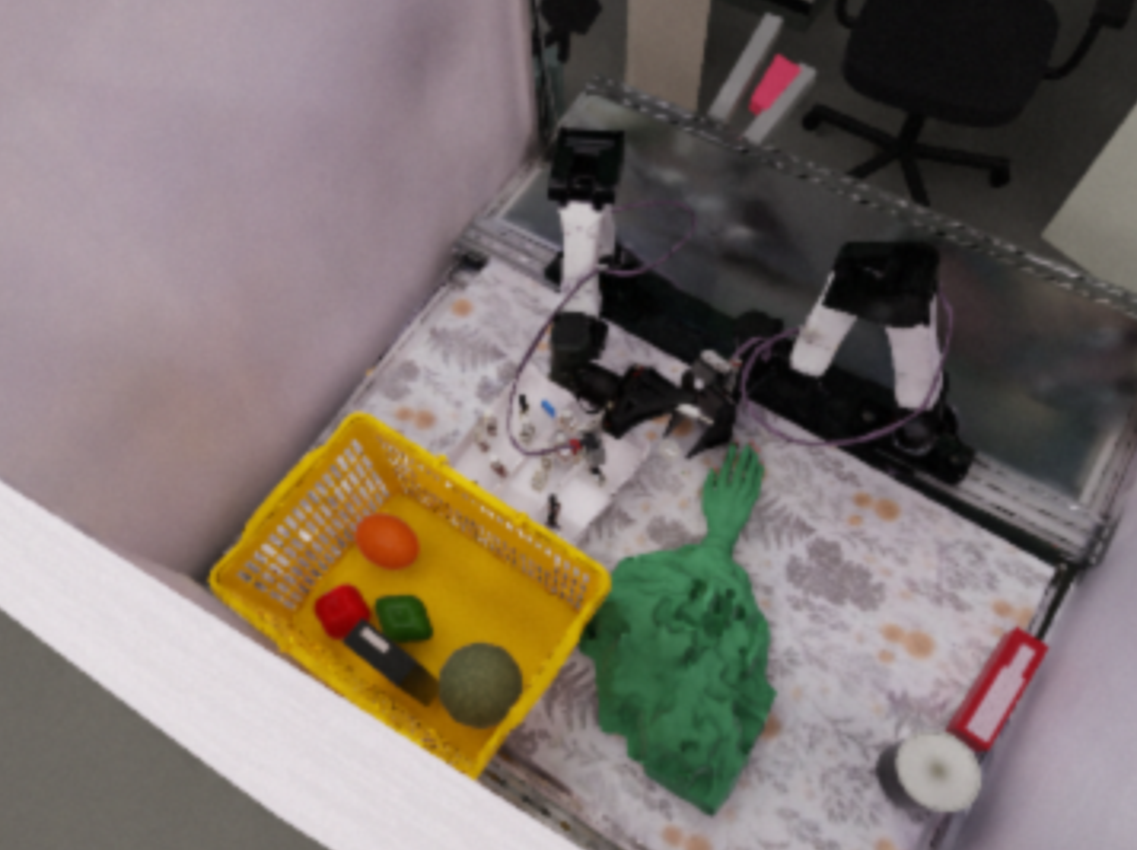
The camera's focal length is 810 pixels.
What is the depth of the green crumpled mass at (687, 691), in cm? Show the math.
True size ≈ 38.4 cm
Endpoints: (652, 551), (718, 811)
Apparent size = √((718 − 652)² + (811 − 551)²) = 268 px
Depth = focal length × true size / apparent size = 810 × 38.4 / 268 = 116.1 cm
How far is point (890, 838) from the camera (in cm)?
113.1
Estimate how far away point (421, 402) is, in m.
1.43
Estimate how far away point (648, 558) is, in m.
1.24
